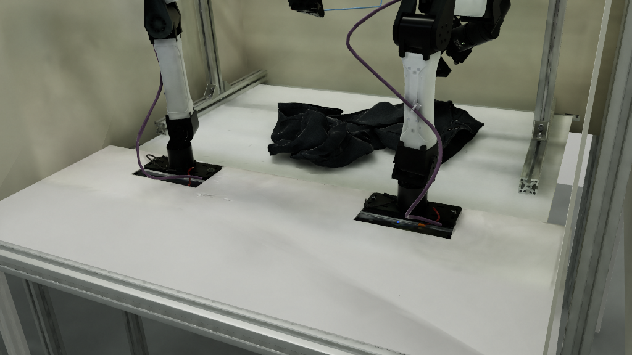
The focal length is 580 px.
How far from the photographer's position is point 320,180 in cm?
141.3

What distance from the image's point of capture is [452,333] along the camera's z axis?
89.0cm

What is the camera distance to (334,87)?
6.944ft

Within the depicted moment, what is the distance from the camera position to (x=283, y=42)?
2.129m

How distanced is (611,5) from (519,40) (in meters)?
0.263

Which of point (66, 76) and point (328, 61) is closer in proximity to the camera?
point (66, 76)

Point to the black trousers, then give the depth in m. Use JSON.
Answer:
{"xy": [336, 143], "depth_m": 1.444}

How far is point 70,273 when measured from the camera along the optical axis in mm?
1080

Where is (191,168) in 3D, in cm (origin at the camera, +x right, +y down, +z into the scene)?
(-31.6, -2.3, 146.1)

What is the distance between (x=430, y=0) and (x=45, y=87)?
950 mm

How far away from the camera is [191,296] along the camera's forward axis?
3.288ft

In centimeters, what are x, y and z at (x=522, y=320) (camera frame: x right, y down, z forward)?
(32.5, 22.5, 91.1)

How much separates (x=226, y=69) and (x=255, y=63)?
15.0 cm

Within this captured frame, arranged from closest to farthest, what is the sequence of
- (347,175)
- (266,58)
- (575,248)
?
(347,175) → (575,248) → (266,58)

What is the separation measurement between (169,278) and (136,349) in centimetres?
96.2

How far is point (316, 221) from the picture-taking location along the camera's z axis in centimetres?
121.4

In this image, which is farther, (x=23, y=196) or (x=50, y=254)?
(x=23, y=196)

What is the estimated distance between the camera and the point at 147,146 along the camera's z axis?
1.658 meters
